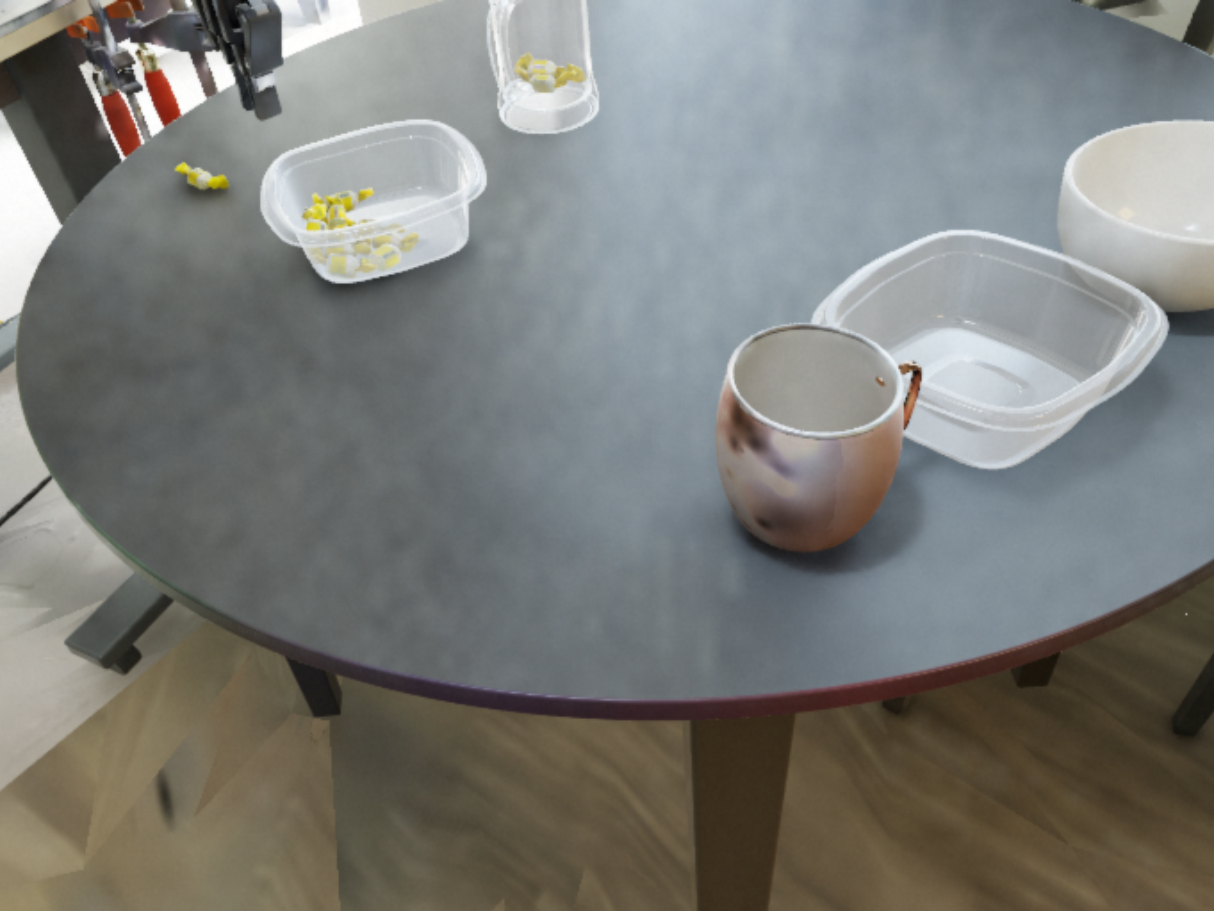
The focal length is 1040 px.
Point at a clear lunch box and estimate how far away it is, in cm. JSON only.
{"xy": [416, 164], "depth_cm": 90.5}
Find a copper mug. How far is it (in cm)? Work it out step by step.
Position in the image: (804, 473)
Edge pixels: (774, 545), (838, 328)
Size in pixels = √((838 - 774)² + (545 - 328)²) = 226 px
Actual size ≈ 12.1 cm
Depth = focal length × actual size / size in pixels = 1040 × 12.1 / 226 = 55.7 cm
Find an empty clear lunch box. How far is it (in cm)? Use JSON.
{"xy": [936, 305], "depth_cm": 70.5}
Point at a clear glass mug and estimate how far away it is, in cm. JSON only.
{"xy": [557, 45], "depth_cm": 91.9}
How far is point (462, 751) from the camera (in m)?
1.374
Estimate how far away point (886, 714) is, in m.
1.344
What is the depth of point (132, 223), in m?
0.933
